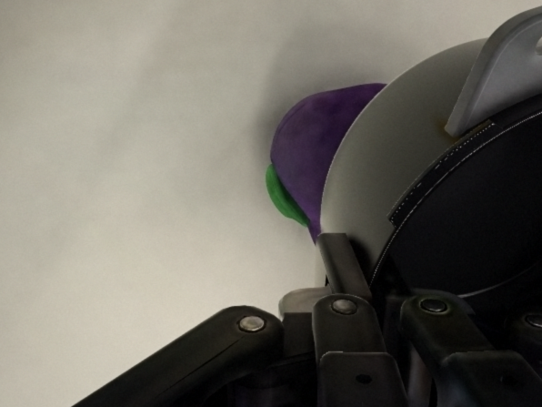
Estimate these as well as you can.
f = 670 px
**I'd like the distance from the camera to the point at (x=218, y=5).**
The camera is 28.2 centimeters from the point at (x=218, y=5).

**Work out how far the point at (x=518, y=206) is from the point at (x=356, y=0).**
I'd say 11.4 centimeters.

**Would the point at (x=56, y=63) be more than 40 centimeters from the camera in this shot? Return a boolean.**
false

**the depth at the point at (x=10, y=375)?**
About 32.7 centimeters from the camera.

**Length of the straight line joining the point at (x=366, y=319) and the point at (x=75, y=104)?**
Straight line: 20.5 centimeters.

